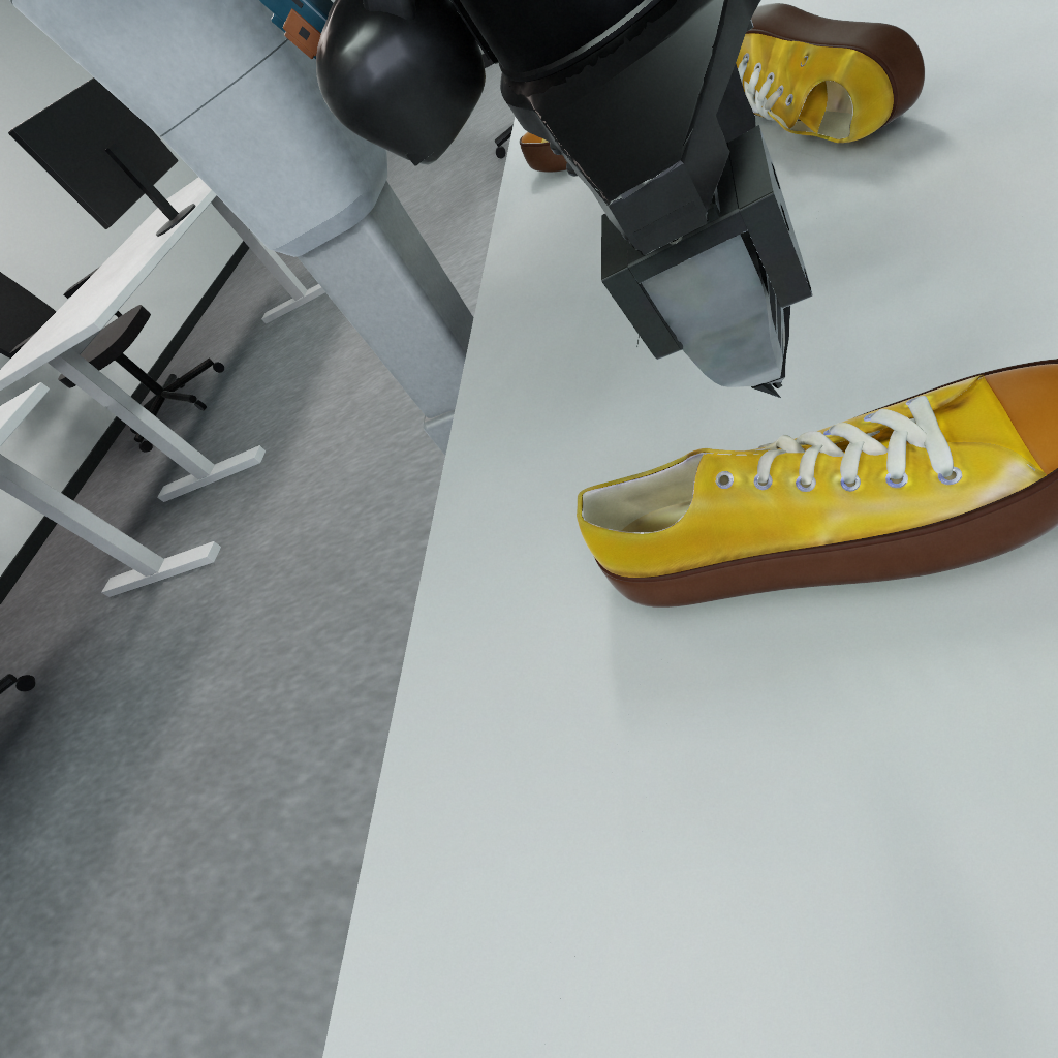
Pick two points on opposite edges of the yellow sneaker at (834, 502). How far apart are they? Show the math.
Real span ≈ 7.3 cm
Endpoints: (815, 430), (856, 583)
Span in pixels = √((856 − 815)² + (583 − 430)²) = 158 px
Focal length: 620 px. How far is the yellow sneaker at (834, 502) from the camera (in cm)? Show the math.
Distance from the camera = focal length × real span ÷ span in pixels = 620 × 7.3 ÷ 158 = 28.6 cm
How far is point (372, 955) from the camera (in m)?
0.30
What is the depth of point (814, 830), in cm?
24.4
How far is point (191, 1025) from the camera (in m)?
1.17
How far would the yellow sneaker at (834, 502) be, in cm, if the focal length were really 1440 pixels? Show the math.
Distance from the camera = focal length × real span ÷ span in pixels = 1440 × 7.3 ÷ 158 = 66.5 cm
